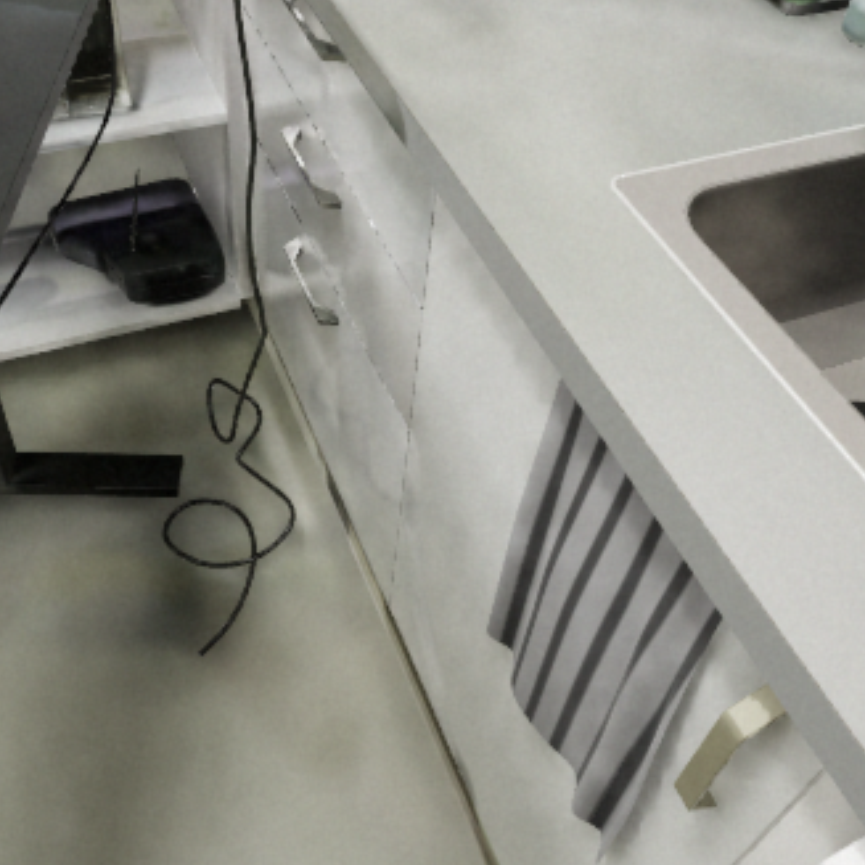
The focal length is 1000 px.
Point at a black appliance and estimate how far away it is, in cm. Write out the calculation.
Position in the image: (178, 268)
Opposite edges: (71, 260), (213, 229)
Size in the image = √((213 − 71)² + (260 − 229)²) = 145 px
Real size ≈ 27.2 cm
Depth = focal length × real size ÷ size in the image = 1000 × 27.2 ÷ 145 = 187.6 cm
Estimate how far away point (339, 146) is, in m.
1.113
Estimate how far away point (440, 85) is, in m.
0.848
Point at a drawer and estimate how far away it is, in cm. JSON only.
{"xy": [297, 326], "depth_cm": 153.5}
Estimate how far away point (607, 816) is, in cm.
83.0
